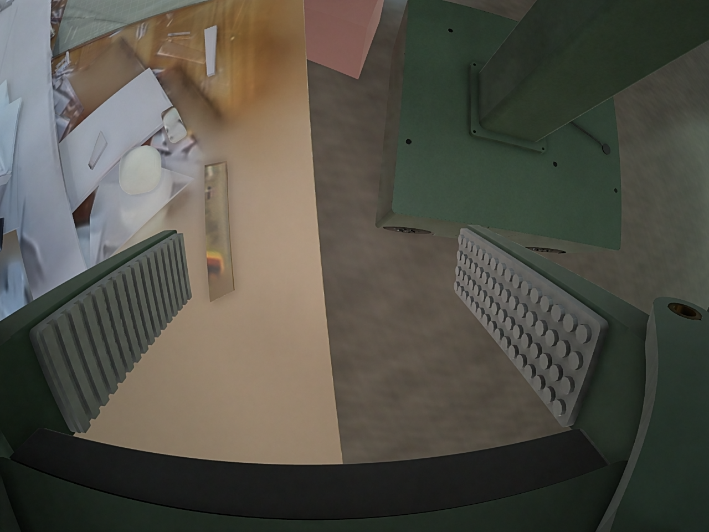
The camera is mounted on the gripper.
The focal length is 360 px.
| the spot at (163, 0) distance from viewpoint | 257 millimetres |
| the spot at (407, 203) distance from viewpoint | 651 millimetres |
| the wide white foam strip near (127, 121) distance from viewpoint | 254 millimetres |
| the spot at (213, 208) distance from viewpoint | 261 millimetres |
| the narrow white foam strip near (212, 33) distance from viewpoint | 259 millimetres |
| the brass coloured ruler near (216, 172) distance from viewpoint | 262 millimetres |
